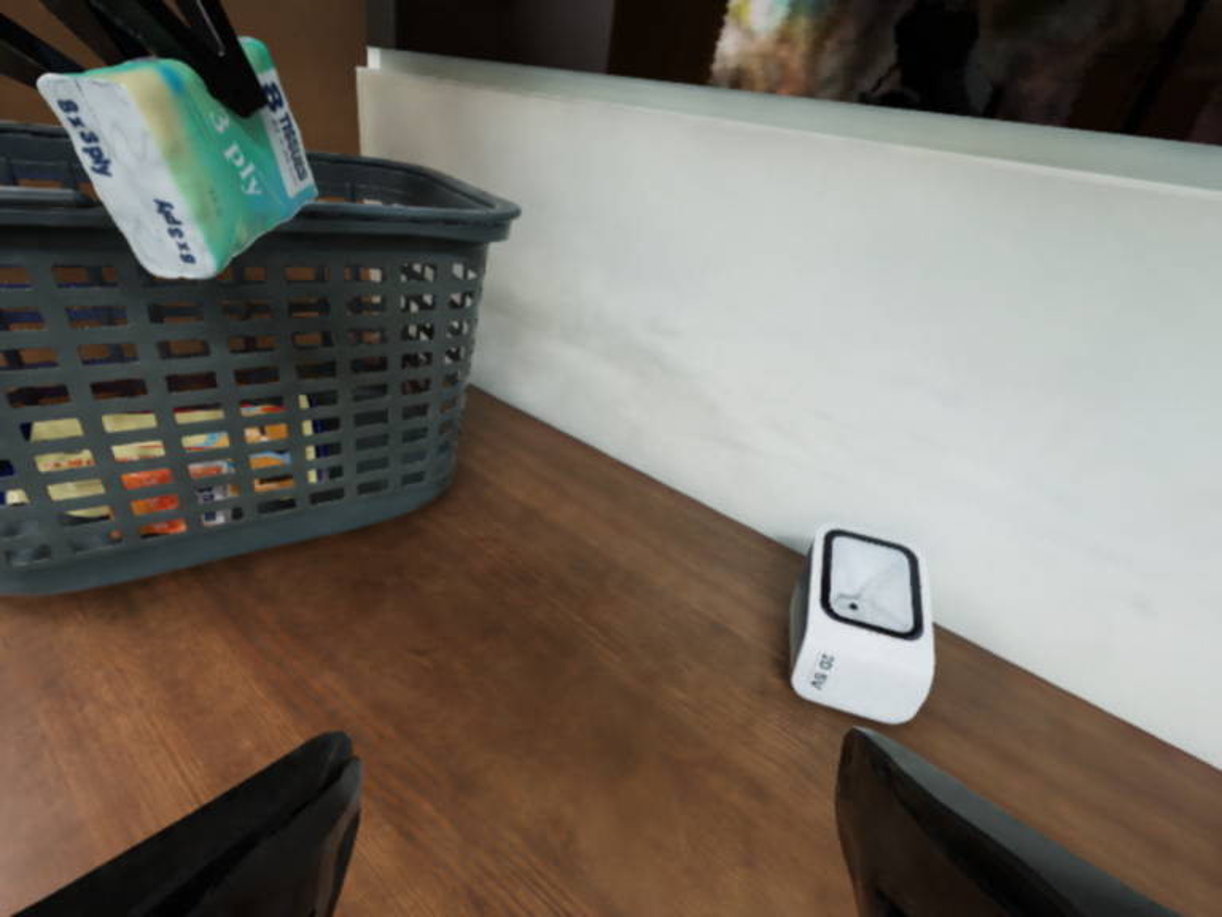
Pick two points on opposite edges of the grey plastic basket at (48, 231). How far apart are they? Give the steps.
Physical size ≈ 39.4 cm
Edges: (5, 358), (472, 358)
Size in the image = 472 − 5 = 467 px
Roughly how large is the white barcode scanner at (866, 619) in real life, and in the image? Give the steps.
Physical size ≈ 14.0 cm
Edges: (844, 711), (888, 535)
Size in the image = √((888 − 844)² + (711 − 535)²) = 181 px
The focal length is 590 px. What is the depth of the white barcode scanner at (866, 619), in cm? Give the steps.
Depth = focal length × physical size ÷ size in the image = 590 × 14.0 ÷ 181 = 45.6 cm
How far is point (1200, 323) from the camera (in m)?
0.369
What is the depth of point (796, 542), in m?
0.594
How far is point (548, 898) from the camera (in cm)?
30.4
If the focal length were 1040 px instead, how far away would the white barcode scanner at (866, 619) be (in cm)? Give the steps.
Depth = focal length × physical size ÷ size in the image = 1040 × 14.0 ÷ 181 = 80.4 cm
